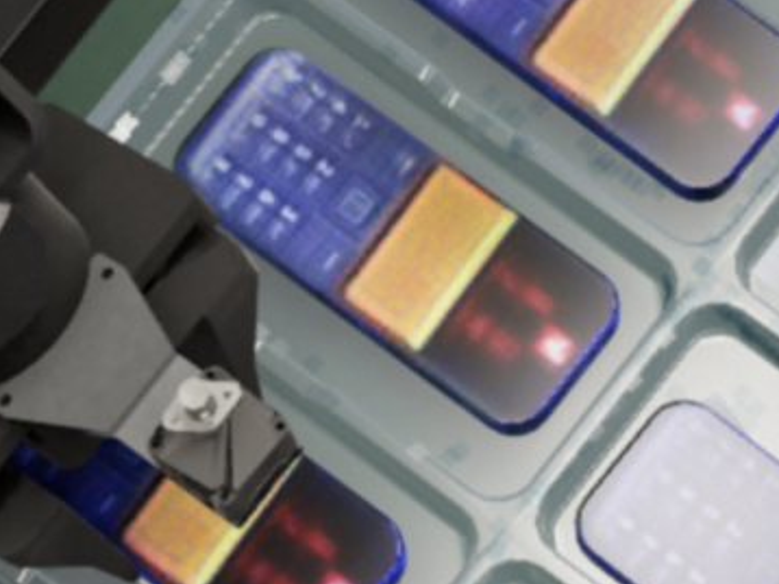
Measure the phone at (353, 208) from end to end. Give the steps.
Real span ~ 12.9 cm
Opposite edges: (212, 104), (580, 376)
Span in the image = sqrt((580 - 212)**2 + (376 - 104)**2) = 458 px
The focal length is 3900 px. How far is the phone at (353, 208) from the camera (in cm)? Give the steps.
Depth = focal length * real span / span in the image = 3900 * 12.9 / 458 = 109.8 cm
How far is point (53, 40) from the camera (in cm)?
169.0
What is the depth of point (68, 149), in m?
0.989
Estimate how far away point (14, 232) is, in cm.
92.2
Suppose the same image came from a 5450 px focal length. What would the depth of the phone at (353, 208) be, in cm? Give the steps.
Depth = focal length * real span / span in the image = 5450 * 12.9 / 458 = 153.5 cm
